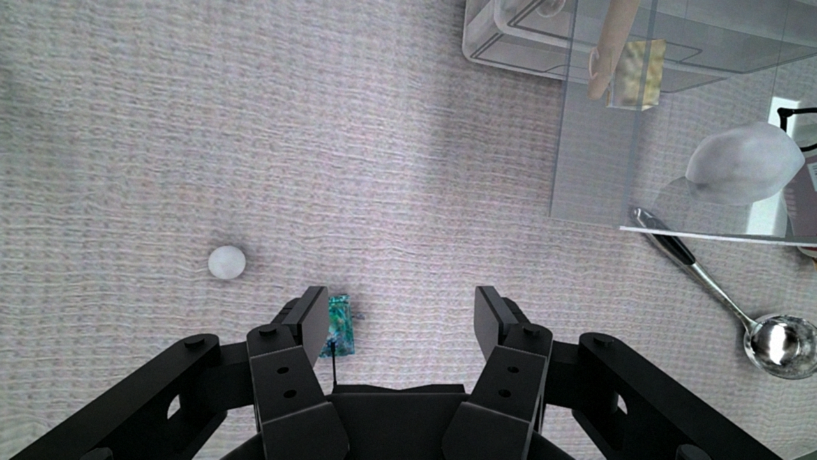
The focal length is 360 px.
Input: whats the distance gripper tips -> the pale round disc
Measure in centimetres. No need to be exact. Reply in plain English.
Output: Distance is 16 centimetres.
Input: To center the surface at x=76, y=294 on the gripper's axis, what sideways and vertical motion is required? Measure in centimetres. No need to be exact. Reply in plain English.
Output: The gripper should go 24 centimetres to the left and 4 centimetres down.
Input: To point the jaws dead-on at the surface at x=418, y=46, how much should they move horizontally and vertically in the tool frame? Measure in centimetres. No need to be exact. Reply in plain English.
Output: The sideways and vertical offset from the gripper's axis to the surface at x=418, y=46 is 1 centimetre to the right and 15 centimetres up.
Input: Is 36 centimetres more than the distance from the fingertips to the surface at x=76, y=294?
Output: Yep
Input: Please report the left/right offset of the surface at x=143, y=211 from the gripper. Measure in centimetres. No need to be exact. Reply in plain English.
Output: It's 19 centimetres to the left.
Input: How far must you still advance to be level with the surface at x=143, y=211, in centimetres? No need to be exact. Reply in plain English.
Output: 12 centimetres in the pointing direction.
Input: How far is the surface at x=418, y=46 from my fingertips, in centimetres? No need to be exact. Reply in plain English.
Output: roughly 23 centimetres
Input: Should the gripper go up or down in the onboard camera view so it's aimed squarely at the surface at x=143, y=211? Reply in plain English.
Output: I'd say up.
